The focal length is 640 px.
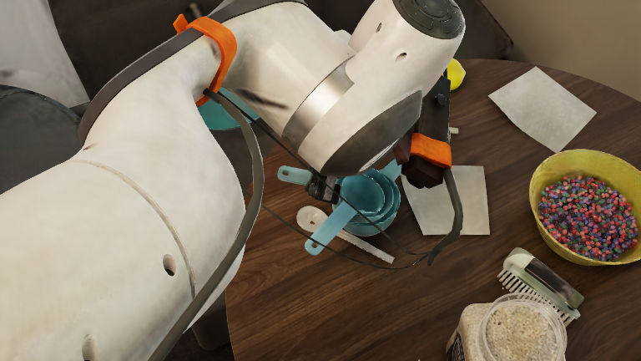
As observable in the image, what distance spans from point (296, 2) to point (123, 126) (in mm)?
229

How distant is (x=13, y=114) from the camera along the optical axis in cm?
180.6

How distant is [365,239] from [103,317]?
631mm

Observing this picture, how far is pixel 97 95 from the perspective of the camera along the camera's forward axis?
0.382 metres

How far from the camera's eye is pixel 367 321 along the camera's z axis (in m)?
0.815

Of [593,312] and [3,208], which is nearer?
[3,208]

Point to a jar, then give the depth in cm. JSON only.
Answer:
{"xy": [482, 350], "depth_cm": 65.7}

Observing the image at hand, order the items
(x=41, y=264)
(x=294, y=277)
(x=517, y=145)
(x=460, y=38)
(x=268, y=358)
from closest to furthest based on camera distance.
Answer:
(x=41, y=264) < (x=460, y=38) < (x=268, y=358) < (x=294, y=277) < (x=517, y=145)

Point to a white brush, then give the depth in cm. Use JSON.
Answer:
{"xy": [542, 280], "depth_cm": 77.9}

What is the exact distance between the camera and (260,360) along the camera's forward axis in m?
0.786

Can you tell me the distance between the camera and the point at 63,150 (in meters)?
1.753

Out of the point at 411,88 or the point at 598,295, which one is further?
the point at 598,295

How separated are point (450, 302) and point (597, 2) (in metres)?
1.115

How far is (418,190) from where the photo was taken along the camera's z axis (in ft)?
3.027

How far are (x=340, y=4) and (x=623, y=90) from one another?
79.8cm

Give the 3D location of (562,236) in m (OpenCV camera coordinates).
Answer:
(0.319, 0.074, 0.846)

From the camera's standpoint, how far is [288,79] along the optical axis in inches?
19.71

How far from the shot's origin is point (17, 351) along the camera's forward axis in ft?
0.797

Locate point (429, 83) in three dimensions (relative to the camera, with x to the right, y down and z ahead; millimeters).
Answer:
(94, -83, 556)
